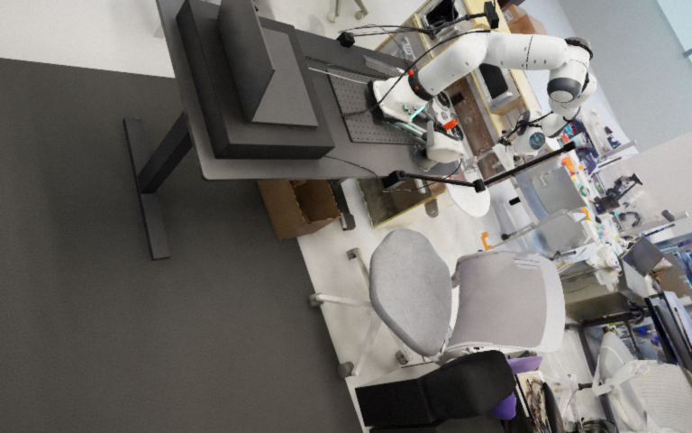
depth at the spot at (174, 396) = 151 cm
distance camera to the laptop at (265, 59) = 98 cm
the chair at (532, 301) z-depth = 171 cm
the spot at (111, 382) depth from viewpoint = 141 cm
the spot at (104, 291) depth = 149 cm
